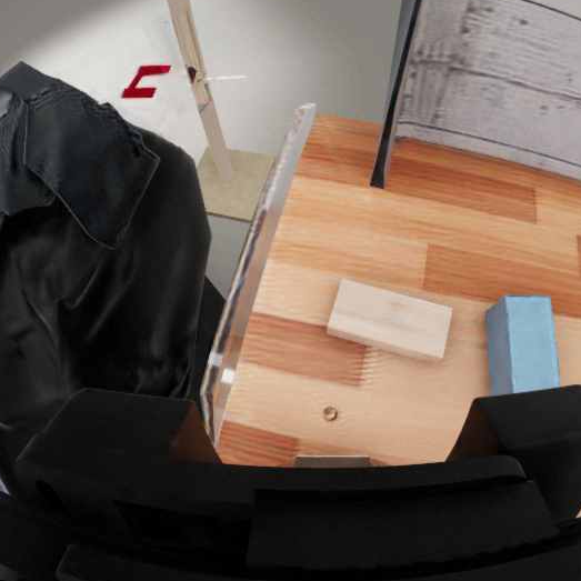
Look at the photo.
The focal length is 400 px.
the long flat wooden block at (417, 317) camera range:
191 mm
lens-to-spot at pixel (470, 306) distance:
205 mm
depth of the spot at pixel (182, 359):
462 mm
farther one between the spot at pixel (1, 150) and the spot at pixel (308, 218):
The spot at pixel (1, 150)
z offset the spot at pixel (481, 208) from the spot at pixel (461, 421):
41 mm
